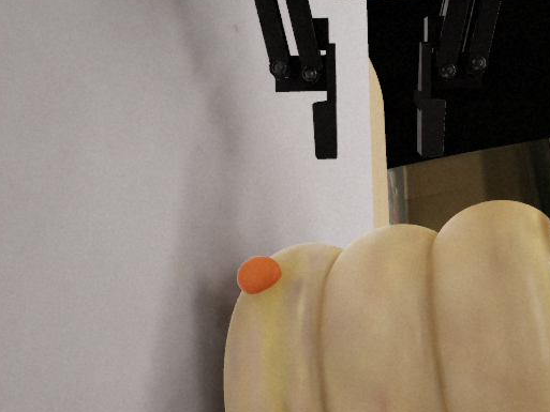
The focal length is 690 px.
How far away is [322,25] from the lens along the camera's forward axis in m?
0.230

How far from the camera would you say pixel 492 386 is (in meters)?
0.162

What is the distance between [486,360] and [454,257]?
3.1cm

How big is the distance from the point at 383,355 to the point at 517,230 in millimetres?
50

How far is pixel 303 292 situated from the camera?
7.95 inches

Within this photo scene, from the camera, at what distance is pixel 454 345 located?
17.1cm

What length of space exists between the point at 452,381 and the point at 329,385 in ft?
0.109

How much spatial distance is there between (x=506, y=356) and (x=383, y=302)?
0.117ft

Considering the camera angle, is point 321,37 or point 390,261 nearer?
point 390,261

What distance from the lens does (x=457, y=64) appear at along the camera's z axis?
0.758ft

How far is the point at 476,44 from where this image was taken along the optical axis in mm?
226

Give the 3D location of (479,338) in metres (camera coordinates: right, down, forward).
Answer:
(0.050, 0.033, 0.166)

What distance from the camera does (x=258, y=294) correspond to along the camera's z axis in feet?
0.674

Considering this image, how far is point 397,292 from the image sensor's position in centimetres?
18.5

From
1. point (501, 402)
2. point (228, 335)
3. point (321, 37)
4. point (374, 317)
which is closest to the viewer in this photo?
point (501, 402)

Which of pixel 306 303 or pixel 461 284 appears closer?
pixel 461 284

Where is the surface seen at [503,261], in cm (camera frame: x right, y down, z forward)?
(5.9, 1.4, 17.4)

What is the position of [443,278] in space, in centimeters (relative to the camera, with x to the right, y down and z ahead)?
(4.5, 1.9, 18.2)

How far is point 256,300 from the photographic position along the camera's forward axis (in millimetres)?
204

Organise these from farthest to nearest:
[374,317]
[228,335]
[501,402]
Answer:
[228,335], [374,317], [501,402]

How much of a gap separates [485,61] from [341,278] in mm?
90

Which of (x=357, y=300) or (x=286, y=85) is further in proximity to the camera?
(x=286, y=85)
